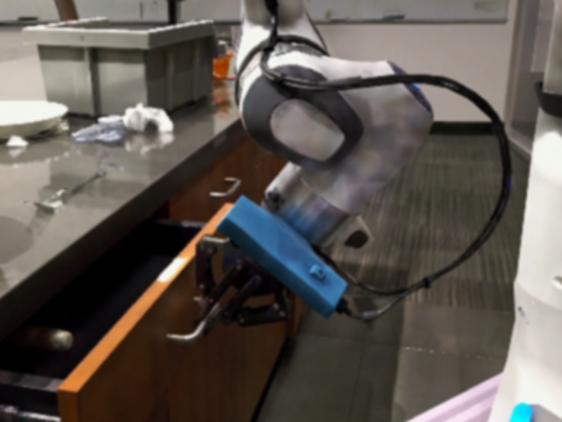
Camera distance of the gray storage bin at (x=124, y=63)? -> ~1322 mm.
Camera distance of point (x=263, y=13)? -> ~724 mm.
Camera distance of point (x=194, y=88)? -> ~1516 mm.
Camera distance of point (x=555, y=355)? -> ~427 mm.
Camera distance of point (x=159, y=317)? -> ~755 mm.
Camera distance of point (x=62, y=285)? -> ~747 mm.
